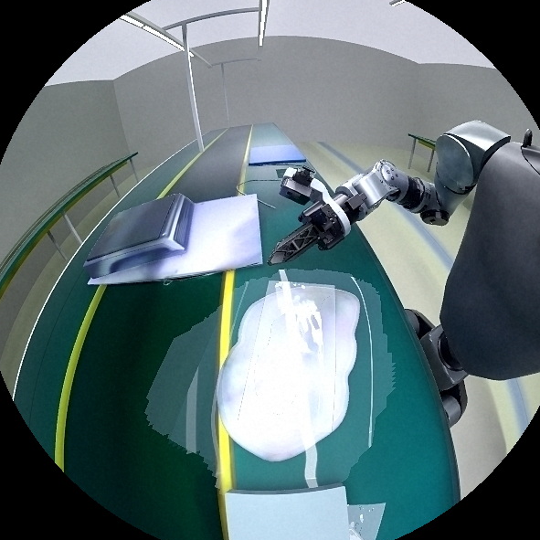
Depth ordering question: the blue slab at (290, 152) in front of the white board at (222, 235) relative to the camera? Write 1 for yes and 0 for no. Answer: 0
Tell me which of the clear plastic bag at (323, 304) and the surface at (375, 238) sits nearer to the lens. Use a full sentence. Answer: Depth-wise, of the clear plastic bag at (323, 304) and the surface at (375, 238), the nearer is the clear plastic bag at (323, 304).
How far into the scene is the surface at (126, 404), counting from the camera (cm)? Roughly is fine. Use a full sentence. Answer: Judging by eye, the surface at (126, 404) is 23 cm from the camera.
Tell me the depth offset from the surface at (456, 365) to the surface at (347, 253). Measure in cm. Roughly is fine. Use a full sentence. Answer: Compared with the surface at (456, 365), the surface at (347, 253) is farther from the lens by 20 cm.
Out of the surface at (473, 248) and the surface at (94, 357), which is closer in? Use a full sentence. Answer: The surface at (473, 248) and the surface at (94, 357) differ in depth, and the closer of them is the surface at (473, 248).
Depth of the surface at (111, 238) from the viewer (cm)? Roughly is fine. Use a full sentence. Answer: The distance between the camera and the surface at (111, 238) comes out to 46 cm.
Report the point-to-point distance between the white board at (222, 235) and the clear plastic bag at (323, 304). Measure in cm. Roughly is fine. Use a full sentence. Answer: Measured point to point, the white board at (222, 235) and the clear plastic bag at (323, 304) are 31 cm apart.
